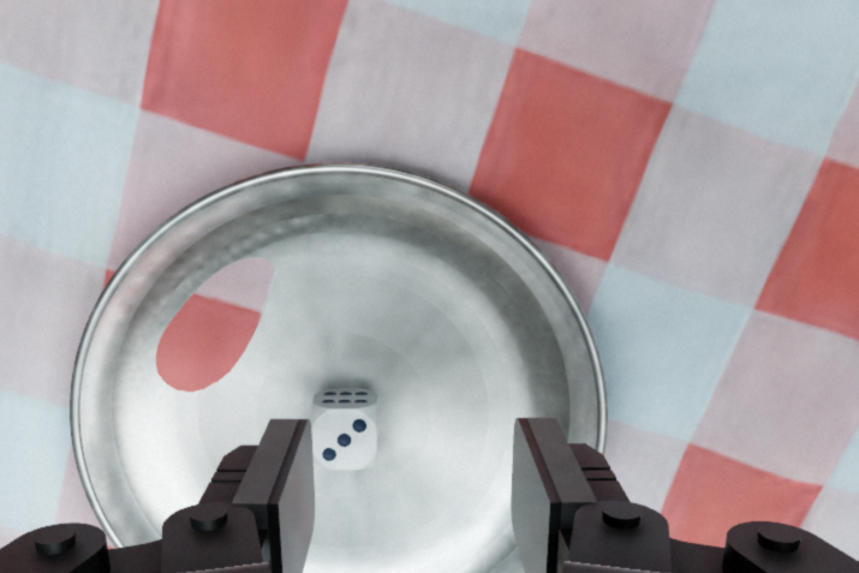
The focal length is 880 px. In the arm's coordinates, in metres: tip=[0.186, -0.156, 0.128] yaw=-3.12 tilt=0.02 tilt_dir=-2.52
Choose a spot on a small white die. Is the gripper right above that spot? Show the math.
Small white die: pixel (353, 436)
Going straight down, the gripper lands at: (405, 351)
Error right in the picture ≈ -0.013 m
Error up in the picture ≈ -0.017 m
Picture right, in the arm's axes = (cos(yaw), sin(yaw)) = (cos(-3.12), sin(-3.12)) = (-1.000, -0.022)
Picture up, in the arm's axes = (-sin(yaw), cos(yaw)) = (0.022, -1.000)
Move = error right * picture right + error up * picture up = -0.013 * (-1.000, -0.022) + (-0.017) * (0.022, -1.000) = (0.013, 0.017) m
New position = tip + move = (0.186, -0.156) + (0.013, 0.017) = (0.199, -0.139) m
Distance to move = sqrt(0.013^2 + 0.017^2) = 0.021 m
Lined up (within 0.02 m)? 0.021 >= 0.02, so no
